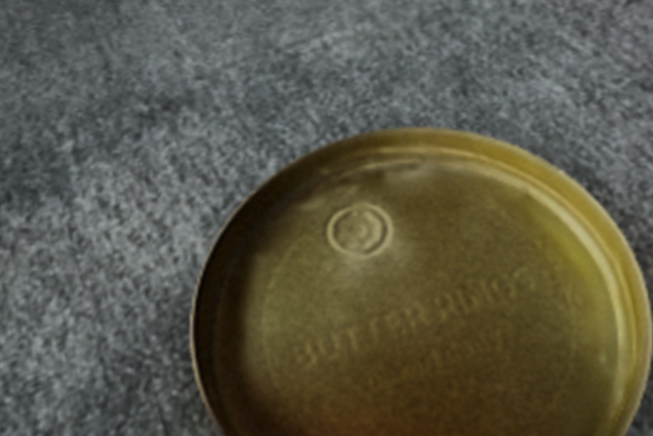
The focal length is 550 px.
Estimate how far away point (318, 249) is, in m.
0.217
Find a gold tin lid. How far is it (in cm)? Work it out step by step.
Location: (369, 311)
Edge pixels: (190, 335), (652, 335)
Size in the image = 652 - 190 = 462 px
Actual size: about 15.7 cm
Depth = focal length * actual size / size in the image = 550 * 15.7 / 462 = 18.7 cm
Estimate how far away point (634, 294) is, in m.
0.190
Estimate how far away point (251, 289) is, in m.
0.209
